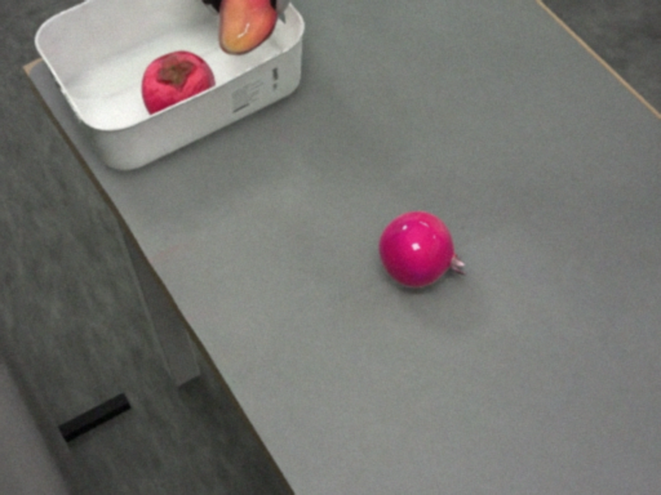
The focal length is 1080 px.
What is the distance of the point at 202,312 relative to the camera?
1147mm

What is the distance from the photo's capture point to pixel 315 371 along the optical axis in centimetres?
110.0

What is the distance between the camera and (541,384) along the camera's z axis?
1080 millimetres

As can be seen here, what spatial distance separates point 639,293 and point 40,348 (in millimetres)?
1262

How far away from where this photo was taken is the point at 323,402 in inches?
42.53

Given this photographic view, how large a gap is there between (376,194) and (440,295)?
0.500 ft

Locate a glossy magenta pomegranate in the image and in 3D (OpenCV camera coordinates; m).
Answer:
(411, 258), at (0.082, 0.011, 1.095)

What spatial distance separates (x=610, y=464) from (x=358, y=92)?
540 millimetres

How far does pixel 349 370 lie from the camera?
1.099m

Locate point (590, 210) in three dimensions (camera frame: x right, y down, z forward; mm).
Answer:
(288, -41, 1199)

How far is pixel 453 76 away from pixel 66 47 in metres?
0.471

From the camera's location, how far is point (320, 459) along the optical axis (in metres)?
1.046

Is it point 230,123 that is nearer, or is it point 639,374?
point 639,374

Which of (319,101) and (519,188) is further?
(319,101)

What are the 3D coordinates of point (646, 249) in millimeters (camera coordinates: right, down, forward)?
(340, 2, 1167)

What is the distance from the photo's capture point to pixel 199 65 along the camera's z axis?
126.8 cm

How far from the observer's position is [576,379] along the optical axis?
108.2 cm
